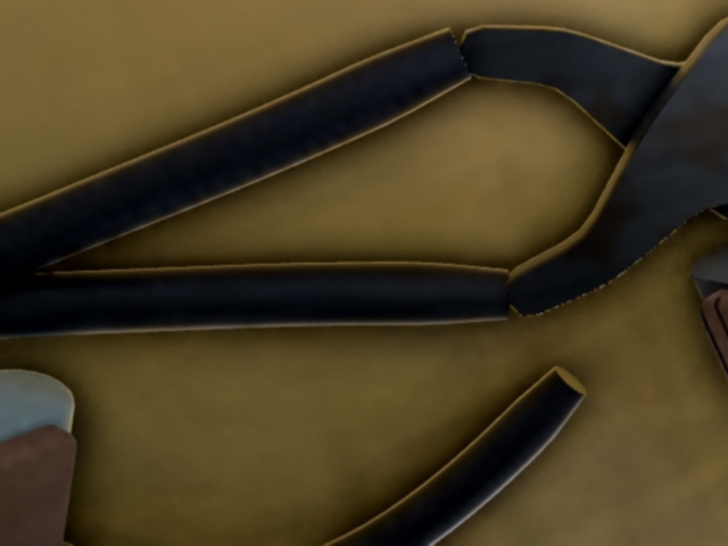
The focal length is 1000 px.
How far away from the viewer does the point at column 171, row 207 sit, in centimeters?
11.5 centimeters
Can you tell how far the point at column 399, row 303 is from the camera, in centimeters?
11.6 centimeters
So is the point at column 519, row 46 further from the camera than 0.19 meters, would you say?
No
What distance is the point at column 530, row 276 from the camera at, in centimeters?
11.5 centimeters
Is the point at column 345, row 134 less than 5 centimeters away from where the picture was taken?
No
